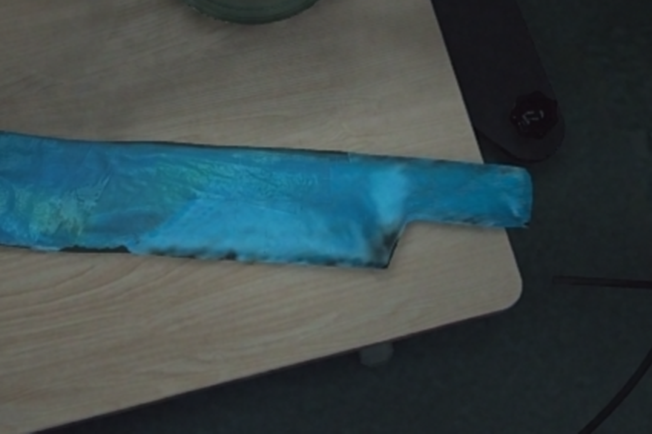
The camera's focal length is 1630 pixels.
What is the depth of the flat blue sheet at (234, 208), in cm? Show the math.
True size ≈ 12.0 cm
Edge pixels: (231, 260), (238, 146)
Size in the image = √((238 - 231)² + (260 - 146)²) = 114 px
Distance from the camera = focal length · true size / size in the image = 1630 · 12.0 / 114 = 171.6 cm
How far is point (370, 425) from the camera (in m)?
2.14
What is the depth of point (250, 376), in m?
1.56
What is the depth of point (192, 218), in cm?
160.8
